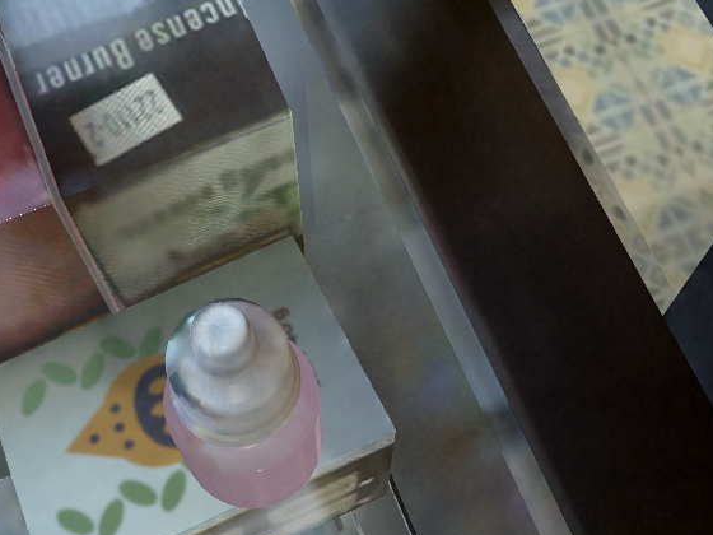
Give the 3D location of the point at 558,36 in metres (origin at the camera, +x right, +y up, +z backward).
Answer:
(0.248, 0.284, -1.397)

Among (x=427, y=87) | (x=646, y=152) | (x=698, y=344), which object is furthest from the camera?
(x=646, y=152)

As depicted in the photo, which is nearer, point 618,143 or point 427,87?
point 427,87

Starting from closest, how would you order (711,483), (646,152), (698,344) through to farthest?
(711,483) → (698,344) → (646,152)

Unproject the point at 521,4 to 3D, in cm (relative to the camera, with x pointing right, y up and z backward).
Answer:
(20.5, 32.7, -141.6)

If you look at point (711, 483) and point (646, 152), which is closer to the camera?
point (711, 483)

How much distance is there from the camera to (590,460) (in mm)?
221

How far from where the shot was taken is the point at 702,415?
0.23m

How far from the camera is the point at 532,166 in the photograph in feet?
0.81

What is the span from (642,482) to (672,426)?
1.3 cm

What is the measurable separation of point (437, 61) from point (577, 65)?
1.17 metres

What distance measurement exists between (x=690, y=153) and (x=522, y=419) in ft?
3.86

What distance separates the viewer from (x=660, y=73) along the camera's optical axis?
1.38 metres

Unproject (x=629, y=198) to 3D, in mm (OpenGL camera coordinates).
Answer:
(314, 80, -1310)

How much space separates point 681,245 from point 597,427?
111.1 centimetres

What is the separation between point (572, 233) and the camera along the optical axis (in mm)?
240

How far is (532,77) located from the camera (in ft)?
4.51

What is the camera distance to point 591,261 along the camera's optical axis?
238 millimetres

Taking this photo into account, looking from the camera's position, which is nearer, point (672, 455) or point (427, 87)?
point (672, 455)

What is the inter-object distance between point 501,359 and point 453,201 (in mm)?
36

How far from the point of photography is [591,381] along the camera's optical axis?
0.23 metres

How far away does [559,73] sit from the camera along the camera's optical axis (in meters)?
1.38
